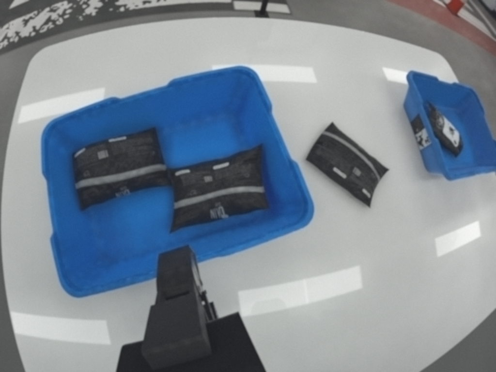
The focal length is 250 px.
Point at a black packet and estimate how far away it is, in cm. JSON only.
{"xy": [231, 185], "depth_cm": 31.3}
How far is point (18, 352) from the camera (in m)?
0.706
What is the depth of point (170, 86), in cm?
31.3
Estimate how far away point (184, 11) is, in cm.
138.8
